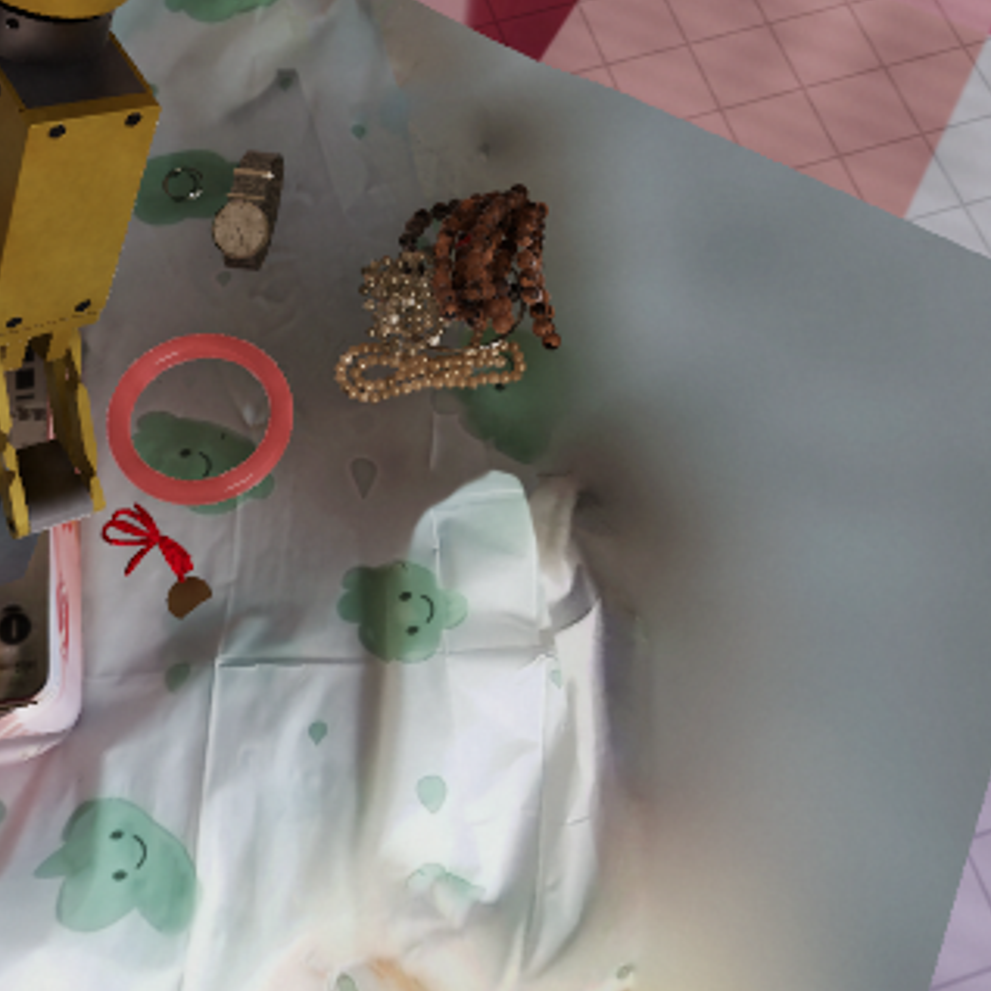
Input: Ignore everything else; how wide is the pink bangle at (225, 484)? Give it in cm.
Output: 8.5 cm
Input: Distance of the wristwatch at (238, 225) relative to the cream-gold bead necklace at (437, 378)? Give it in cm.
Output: 11.9 cm
